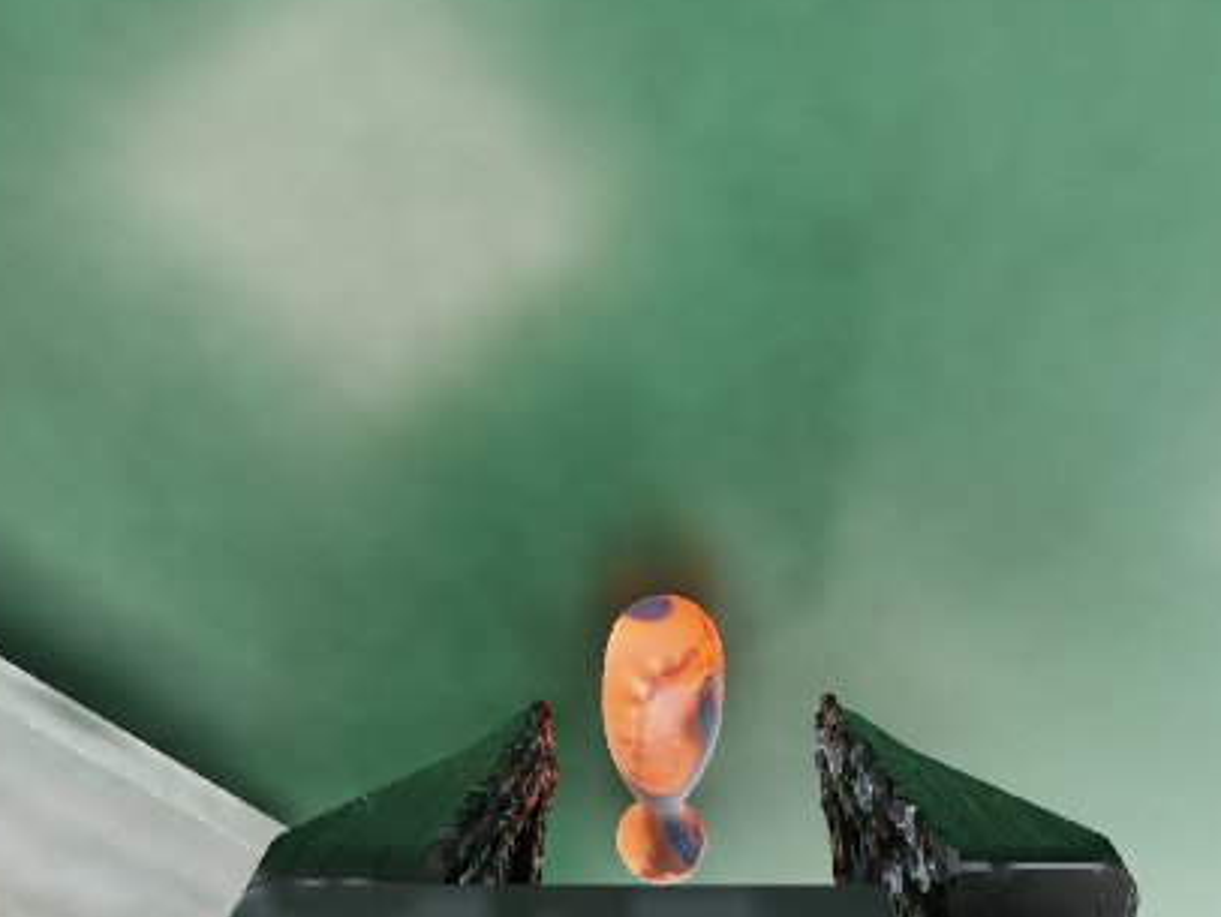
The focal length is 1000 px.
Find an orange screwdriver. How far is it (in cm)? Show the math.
Position in the image: (657, 674)
Edges: (607, 739), (715, 739)
Apparent size = 715 - 607 = 108 px
Real size ≈ 2.0 cm
Distance from the camera = focal length * real size / apparent size = 1000 * 2.0 / 108 = 18.5 cm
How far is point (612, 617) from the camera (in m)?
0.190
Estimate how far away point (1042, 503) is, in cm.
17.1
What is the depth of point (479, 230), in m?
0.134
